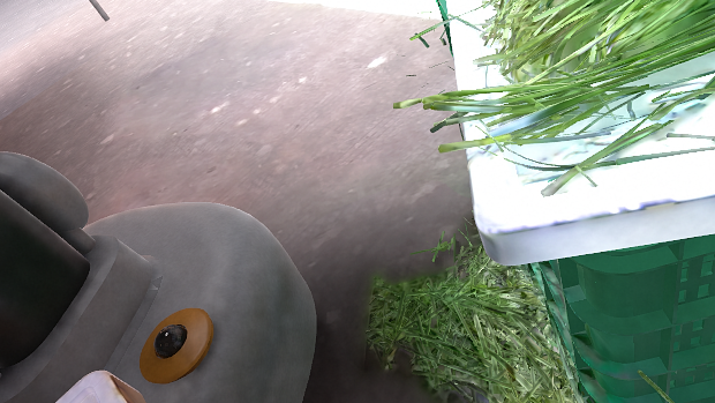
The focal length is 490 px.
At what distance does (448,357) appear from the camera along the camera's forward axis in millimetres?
707

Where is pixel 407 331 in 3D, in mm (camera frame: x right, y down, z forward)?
(77, 201, 750)

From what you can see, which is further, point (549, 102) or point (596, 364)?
point (596, 364)

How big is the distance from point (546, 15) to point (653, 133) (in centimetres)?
14.9

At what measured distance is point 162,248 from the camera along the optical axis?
0.710 meters

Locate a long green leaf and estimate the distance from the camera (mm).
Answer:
(510, 127), 377 mm

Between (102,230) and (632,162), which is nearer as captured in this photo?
(632,162)

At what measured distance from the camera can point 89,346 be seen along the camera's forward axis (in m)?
0.561

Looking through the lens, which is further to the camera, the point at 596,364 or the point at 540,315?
the point at 540,315

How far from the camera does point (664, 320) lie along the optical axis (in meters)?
0.396

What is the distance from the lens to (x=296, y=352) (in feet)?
2.226

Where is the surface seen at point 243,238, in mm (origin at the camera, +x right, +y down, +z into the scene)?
(-160, 52, 685)

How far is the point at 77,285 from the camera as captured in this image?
0.583 m

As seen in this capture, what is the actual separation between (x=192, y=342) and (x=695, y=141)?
0.520 metres

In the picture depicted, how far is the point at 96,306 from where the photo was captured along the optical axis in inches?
22.62

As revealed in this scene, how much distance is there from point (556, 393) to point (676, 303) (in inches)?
9.38

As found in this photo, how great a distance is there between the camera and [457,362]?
700mm

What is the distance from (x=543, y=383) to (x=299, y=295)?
354 mm
